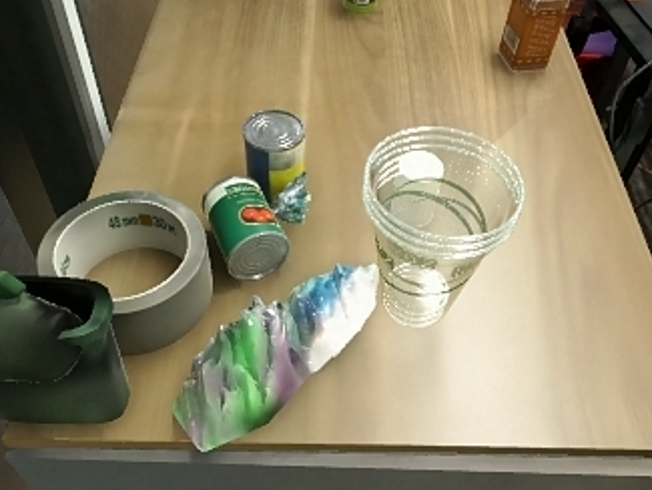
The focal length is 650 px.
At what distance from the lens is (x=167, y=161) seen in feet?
1.814

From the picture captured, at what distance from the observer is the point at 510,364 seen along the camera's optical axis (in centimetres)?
43.8

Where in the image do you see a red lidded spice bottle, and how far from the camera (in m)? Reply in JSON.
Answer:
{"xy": [538, 39], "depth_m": 0.632}

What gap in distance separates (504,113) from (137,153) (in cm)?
34.1

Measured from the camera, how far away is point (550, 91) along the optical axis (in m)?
0.643

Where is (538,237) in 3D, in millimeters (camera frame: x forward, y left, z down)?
(514, -173, -6)

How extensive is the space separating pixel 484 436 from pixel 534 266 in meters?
0.152

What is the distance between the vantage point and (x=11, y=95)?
0.536m

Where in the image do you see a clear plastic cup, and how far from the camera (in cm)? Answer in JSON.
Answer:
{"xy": [442, 193], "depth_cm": 43.1}

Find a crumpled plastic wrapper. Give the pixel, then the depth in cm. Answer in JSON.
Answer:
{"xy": [265, 364], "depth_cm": 39.7}

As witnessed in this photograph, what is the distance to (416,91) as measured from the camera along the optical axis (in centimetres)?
63.2

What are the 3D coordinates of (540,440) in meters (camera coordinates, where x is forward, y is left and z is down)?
(0.403, -0.136, 0.123)

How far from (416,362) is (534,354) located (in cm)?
8.4

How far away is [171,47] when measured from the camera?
0.661m

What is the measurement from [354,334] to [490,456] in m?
0.118

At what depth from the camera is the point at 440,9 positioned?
2.414 ft

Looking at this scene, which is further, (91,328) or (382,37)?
(382,37)

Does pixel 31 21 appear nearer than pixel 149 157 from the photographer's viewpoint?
Yes

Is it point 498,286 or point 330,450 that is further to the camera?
point 498,286

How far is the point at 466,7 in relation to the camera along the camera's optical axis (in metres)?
0.742
